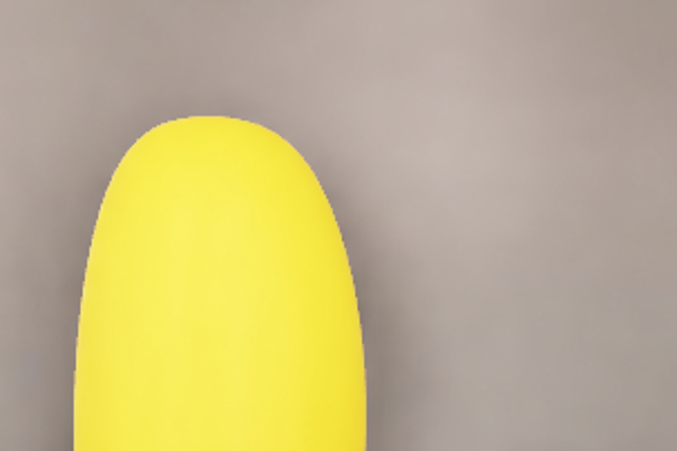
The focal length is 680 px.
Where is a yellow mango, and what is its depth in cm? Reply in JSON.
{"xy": [240, 322], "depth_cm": 10.6}
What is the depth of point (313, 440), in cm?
10.6
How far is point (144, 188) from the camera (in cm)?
11.7
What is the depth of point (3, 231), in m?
0.163
